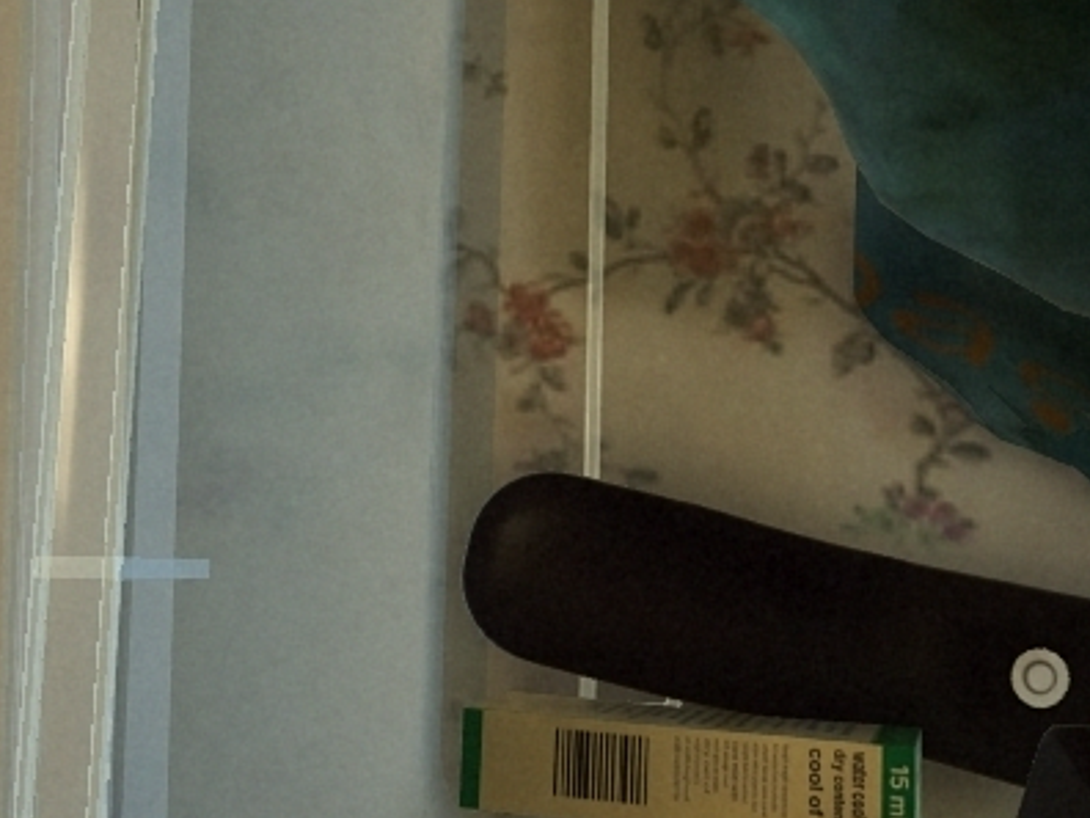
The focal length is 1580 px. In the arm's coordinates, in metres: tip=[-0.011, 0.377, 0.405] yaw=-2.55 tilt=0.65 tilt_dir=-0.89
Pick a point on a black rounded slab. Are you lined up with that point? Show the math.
Black rounded slab: at (593, 565)
Spot straight below the gripper: (455, 511)
Offset right in the picture ≈ 0.035 m
Offset up in the picture ≈ -0.013 m
Picture right, in the arm's axes = (cos(yaw), sin(yaw)) = (cos(-2.55), sin(-2.55)) = (-0.830, -0.558)
Picture up, in the arm's axes = (-sin(yaw), cos(yaw)) = (0.558, -0.830)
Move = offset right × picture right + offset up × picture up = 0.035 × (-0.830, -0.558) + (-0.013) × (0.558, -0.830) = (-0.036, -0.009) m
Target = tip + move = (-0.011, 0.377) + (-0.036, -0.009) = (-0.047, 0.368) m
Distance to move = √((-0.036)² + (-0.009)²) = 0.037 m
Lined up (within 0.02 m)? 0.037 ≥ 0.02, so no
